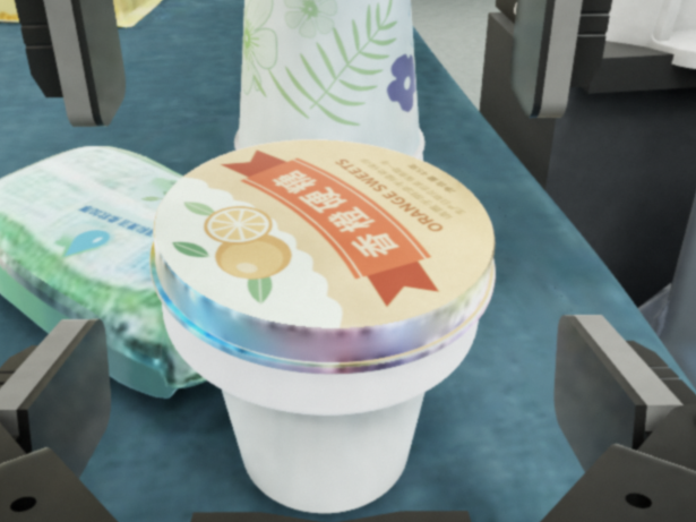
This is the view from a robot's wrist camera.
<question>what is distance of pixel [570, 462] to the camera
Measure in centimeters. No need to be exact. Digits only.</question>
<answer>21</answer>
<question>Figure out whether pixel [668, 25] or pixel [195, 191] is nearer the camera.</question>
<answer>pixel [195, 191]</answer>
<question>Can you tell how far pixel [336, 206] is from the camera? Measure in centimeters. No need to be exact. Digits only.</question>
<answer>18</answer>
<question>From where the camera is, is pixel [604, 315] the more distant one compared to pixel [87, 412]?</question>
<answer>Yes</answer>
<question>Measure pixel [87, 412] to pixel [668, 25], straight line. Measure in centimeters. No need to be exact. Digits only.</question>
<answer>39</answer>
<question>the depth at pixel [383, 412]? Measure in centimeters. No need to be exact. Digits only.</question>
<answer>18</answer>
